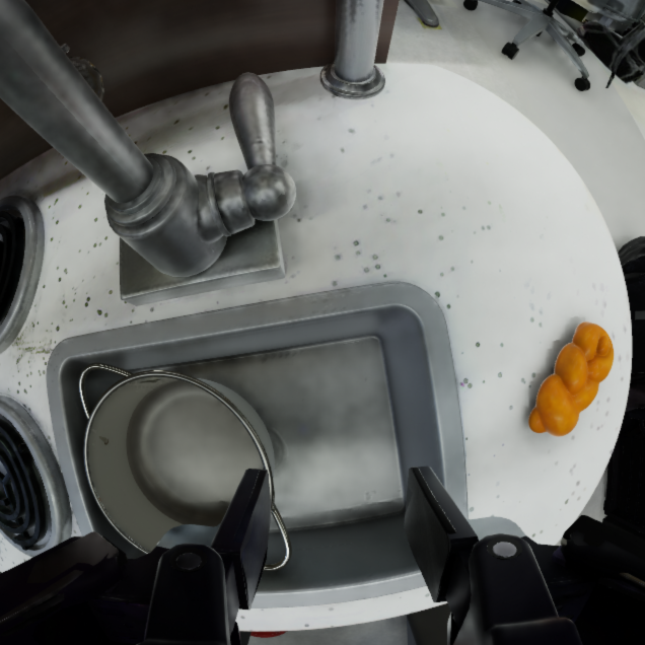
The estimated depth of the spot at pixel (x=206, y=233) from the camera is thirteen centimetres.
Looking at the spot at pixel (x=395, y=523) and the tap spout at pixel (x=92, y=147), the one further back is the spot at pixel (x=395, y=523).
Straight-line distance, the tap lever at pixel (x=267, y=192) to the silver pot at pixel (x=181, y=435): nineteen centimetres.
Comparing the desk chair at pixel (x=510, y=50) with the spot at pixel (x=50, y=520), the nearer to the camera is the spot at pixel (x=50, y=520).
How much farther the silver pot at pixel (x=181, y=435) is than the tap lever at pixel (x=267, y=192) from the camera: ten centimetres.
